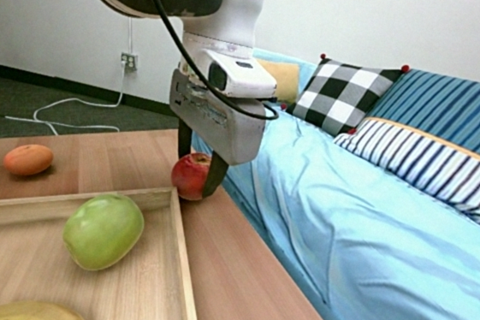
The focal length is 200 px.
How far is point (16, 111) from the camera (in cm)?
134.2
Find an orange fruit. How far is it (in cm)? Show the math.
Location: (25, 157)
Opposite edges: (26, 145), (31, 174)
Apparent size = sqrt((31 - 26)^2 + (174 - 145)^2) = 29 px
True size: about 4.5 cm
Distance from the camera = focal length * true size / apparent size = 200 * 4.5 / 29 = 31.0 cm
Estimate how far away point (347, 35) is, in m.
1.49
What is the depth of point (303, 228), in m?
0.49
